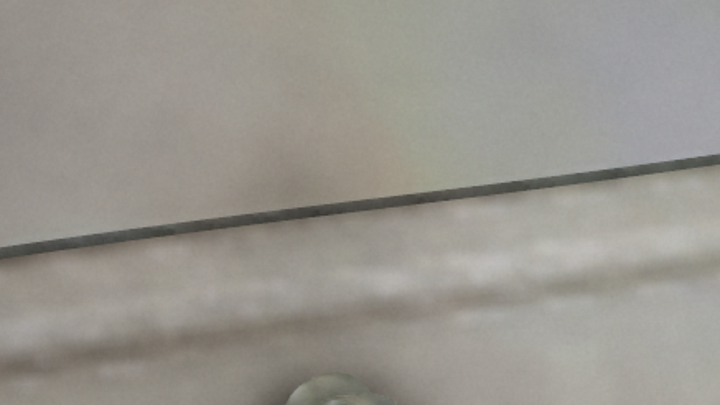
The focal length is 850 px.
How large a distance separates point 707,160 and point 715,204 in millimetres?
14

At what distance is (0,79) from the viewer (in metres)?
0.209

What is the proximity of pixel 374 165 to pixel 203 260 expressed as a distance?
4.5 cm

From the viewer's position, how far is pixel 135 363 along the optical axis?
0.174 m

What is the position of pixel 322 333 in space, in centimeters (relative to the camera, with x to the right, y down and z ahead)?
(-0.8, 2.7, 17.8)

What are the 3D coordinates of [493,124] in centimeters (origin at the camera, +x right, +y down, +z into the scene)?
(3.2, -1.9, 20.4)

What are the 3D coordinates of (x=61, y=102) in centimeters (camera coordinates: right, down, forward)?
(-6.9, -2.3, 20.6)

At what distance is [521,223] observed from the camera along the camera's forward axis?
190mm

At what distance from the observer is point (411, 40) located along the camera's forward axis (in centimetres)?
21.6

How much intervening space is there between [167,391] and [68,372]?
21 mm

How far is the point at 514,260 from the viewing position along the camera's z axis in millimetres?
187

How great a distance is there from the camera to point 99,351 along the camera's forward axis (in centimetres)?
17.8

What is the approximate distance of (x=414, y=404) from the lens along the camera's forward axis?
0.558 ft

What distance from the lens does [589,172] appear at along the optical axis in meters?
0.199

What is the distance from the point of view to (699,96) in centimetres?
20.8
